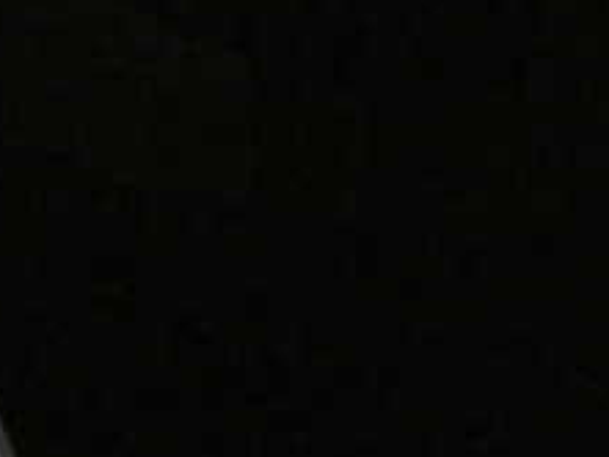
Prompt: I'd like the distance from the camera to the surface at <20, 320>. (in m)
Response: 0.086 m.

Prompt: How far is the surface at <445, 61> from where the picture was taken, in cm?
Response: 7.8 cm.

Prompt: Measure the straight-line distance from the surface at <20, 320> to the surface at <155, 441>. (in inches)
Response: 0.5 in.

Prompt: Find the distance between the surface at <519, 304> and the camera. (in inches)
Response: 3.2 in.

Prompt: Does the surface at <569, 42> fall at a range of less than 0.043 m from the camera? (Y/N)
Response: N.

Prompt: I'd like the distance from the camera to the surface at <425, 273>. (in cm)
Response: 8.2 cm.

